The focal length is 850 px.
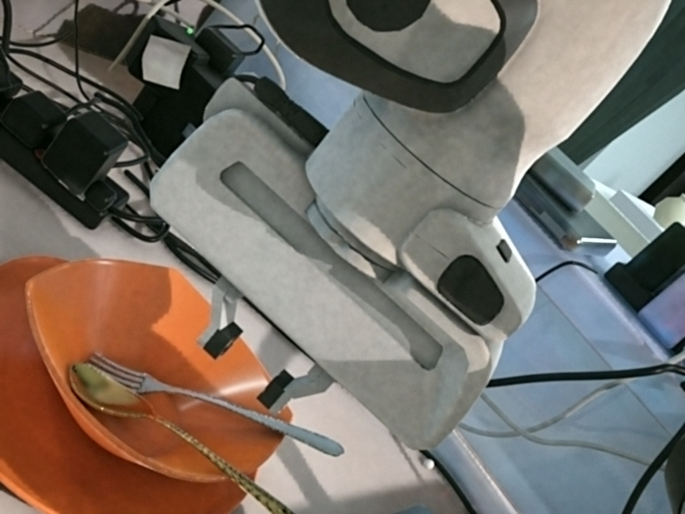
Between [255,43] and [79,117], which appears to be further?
[255,43]

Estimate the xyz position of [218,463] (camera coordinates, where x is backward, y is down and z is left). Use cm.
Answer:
(-53.9, 13.1, 7.9)

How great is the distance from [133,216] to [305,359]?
0.741ft

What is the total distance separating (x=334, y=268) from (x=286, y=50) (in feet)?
2.268

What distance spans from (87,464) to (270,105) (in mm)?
270

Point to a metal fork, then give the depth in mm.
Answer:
(326, 443), 609 mm

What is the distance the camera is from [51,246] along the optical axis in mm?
704

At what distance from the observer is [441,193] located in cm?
37.2

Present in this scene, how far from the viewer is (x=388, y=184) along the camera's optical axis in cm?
37.4

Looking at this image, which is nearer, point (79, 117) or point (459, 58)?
point (459, 58)

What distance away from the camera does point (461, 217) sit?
379mm

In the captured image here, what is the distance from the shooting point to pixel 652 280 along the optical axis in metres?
0.830

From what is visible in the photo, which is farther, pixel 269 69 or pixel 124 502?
pixel 269 69

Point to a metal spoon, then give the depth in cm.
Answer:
(91, 392), 57.8 cm

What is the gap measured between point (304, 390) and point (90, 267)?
23.6 cm

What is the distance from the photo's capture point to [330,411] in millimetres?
814

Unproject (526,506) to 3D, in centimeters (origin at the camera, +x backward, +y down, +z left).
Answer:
(-84.6, 24.8, -18.3)

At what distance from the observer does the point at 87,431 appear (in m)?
0.539

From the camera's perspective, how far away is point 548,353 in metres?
0.849
